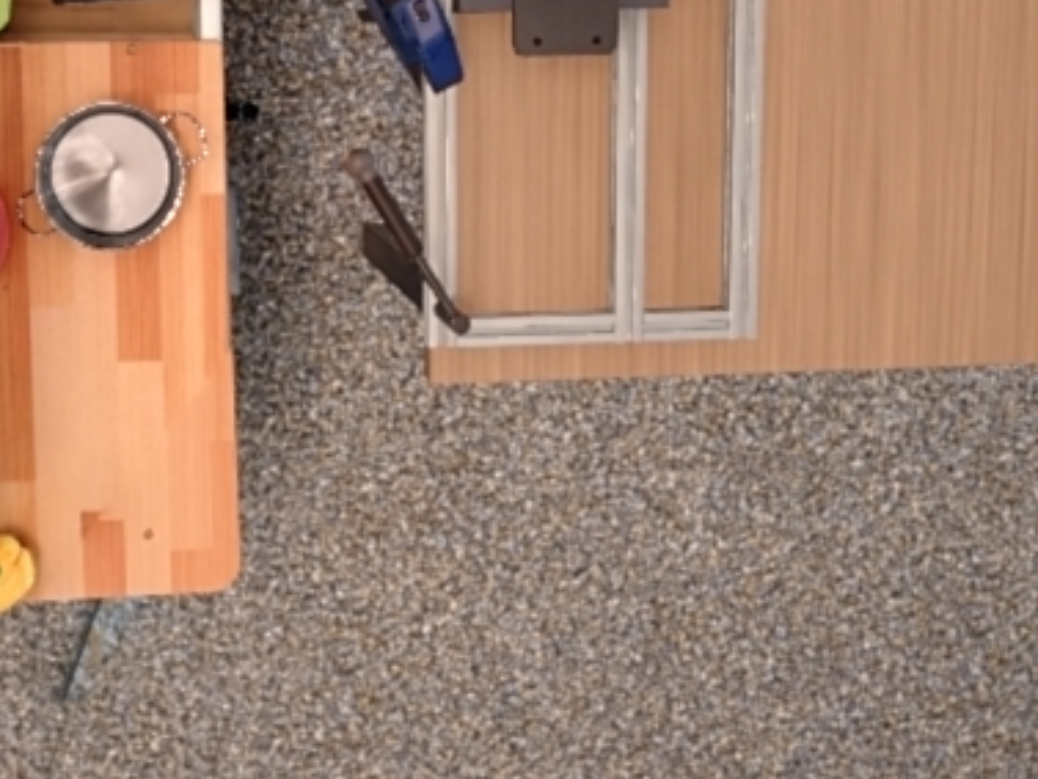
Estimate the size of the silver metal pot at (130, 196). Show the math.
Actual size ≈ 9.9 cm
Edges: (36, 156), (184, 192)
Size in the image = √((184 - 36)² + (192 - 156)²) = 152 px
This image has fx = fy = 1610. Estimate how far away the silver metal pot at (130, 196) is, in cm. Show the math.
Distance = focal length · actual size / size in the image = 1610 · 9.9 / 152 = 104.9 cm
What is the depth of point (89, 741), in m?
1.673
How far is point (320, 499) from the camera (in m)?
1.671
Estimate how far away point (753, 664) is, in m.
1.741
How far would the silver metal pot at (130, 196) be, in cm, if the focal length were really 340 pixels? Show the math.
Distance = focal length · actual size / size in the image = 340 · 9.9 / 152 = 22.1 cm
